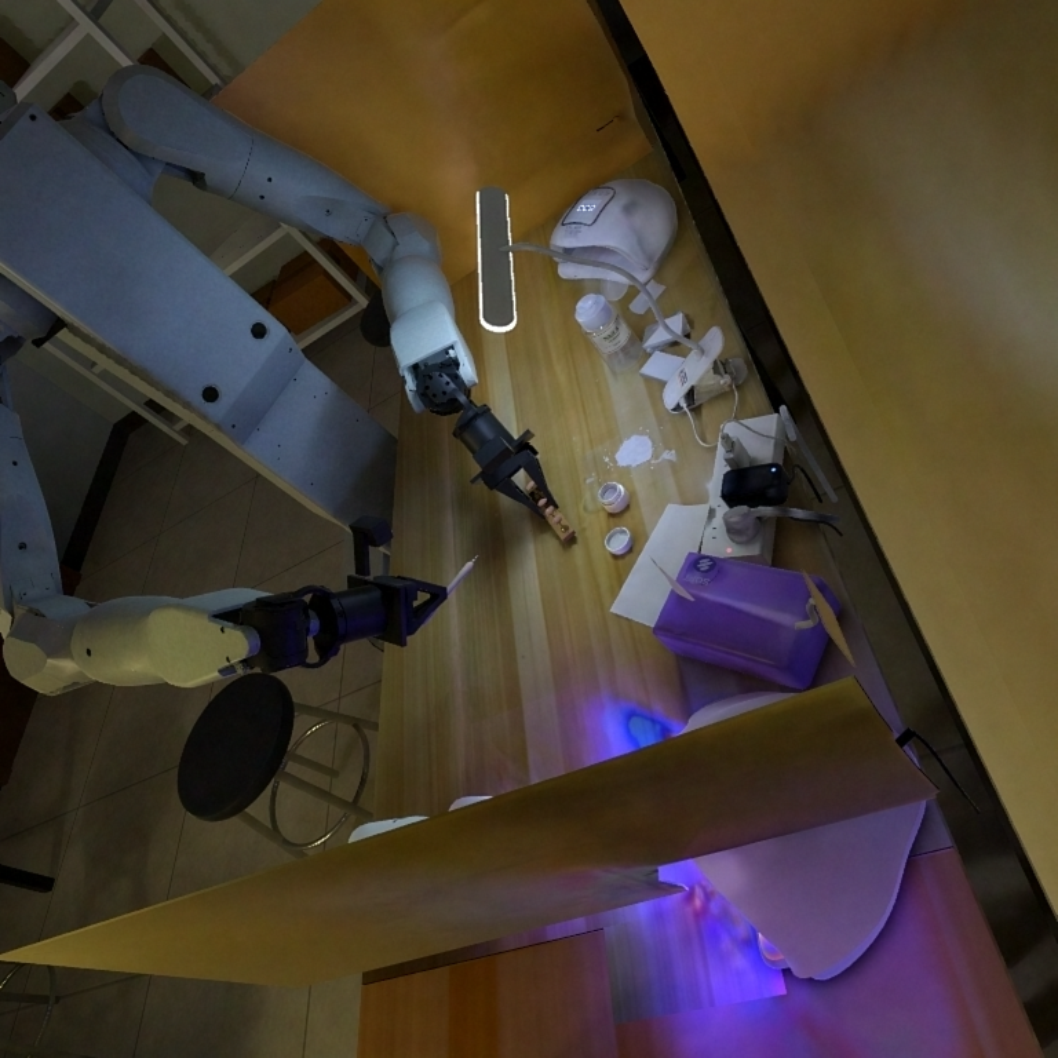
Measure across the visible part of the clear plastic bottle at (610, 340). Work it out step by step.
True size ≈ 12.1 cm
Endpoints: (600, 290), (618, 374)
Size in the image = √((618 - 600)² + (374 - 290)²) = 86 px
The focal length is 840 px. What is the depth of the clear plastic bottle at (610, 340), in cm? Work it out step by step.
Distance = focal length · true size / size in the image = 840 · 12.1 / 86 = 118.2 cm
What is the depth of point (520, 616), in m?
1.069
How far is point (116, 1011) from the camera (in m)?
2.211
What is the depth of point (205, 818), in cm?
169.0
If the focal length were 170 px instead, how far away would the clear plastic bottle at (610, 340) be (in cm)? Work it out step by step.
Distance = focal length · true size / size in the image = 170 · 12.1 / 86 = 23.9 cm
